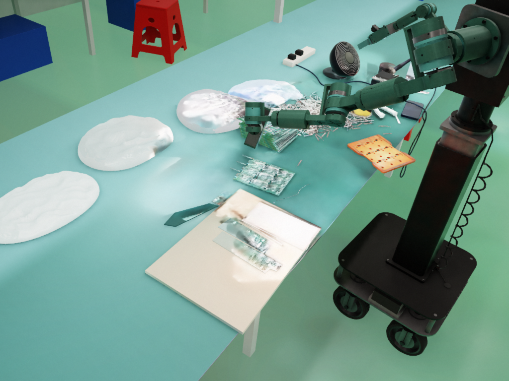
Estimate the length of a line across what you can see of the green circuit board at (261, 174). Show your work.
Physical span ~ 18.1 cm
Opposite edges: (242, 167), (286, 184)
Span in pixels = sqrt((286 - 242)**2 + (184 - 167)**2) = 47 px
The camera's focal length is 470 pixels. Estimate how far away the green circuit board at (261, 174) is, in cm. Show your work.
Distance from the camera = focal length * physical span / span in pixels = 470 * 18.1 / 47 = 181.0 cm
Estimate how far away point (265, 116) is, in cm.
149.9
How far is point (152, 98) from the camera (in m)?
2.142
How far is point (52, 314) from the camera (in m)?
1.215
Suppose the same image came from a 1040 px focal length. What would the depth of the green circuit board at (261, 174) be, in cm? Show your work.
Distance from the camera = focal length * physical span / span in pixels = 1040 * 18.1 / 47 = 400.5 cm
